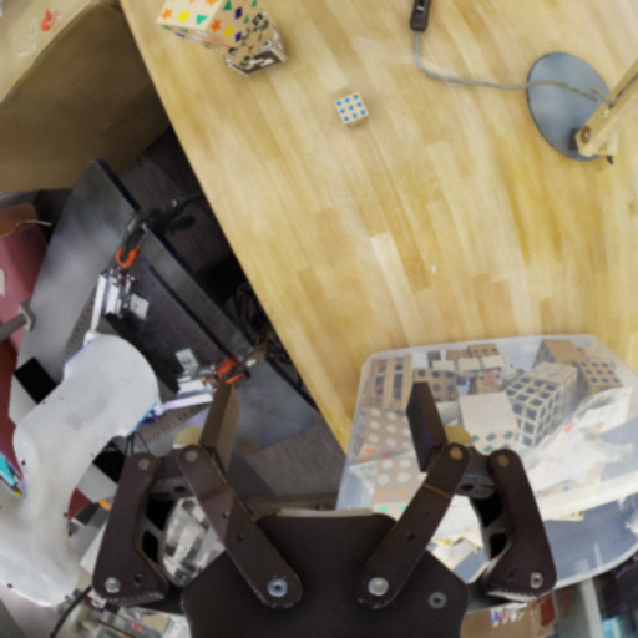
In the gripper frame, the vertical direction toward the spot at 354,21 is up.
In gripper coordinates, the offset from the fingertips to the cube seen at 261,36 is 6.0cm to the left, 23.1cm up and 22.7cm forward.
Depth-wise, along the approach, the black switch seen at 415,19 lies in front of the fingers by 26.0cm.
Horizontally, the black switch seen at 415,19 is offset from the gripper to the right.
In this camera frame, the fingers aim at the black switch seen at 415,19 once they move up.
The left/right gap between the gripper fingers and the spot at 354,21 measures 4.0cm to the right.
